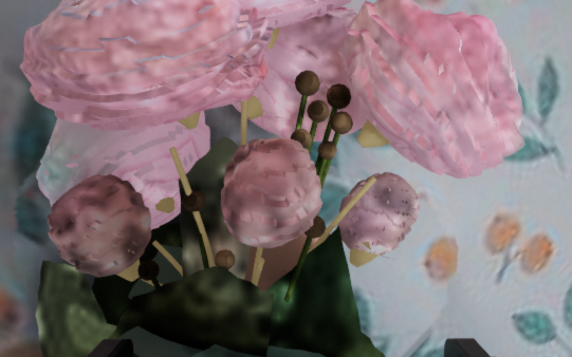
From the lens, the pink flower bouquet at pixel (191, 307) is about 15.1 cm away.
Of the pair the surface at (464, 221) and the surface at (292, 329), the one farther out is the surface at (464, 221).
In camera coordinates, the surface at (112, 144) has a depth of 15.8 cm.
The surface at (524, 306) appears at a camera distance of 29.4 cm.
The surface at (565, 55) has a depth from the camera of 27.1 cm.
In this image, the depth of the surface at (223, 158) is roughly 16.3 cm.
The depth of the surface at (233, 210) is 13.0 cm.
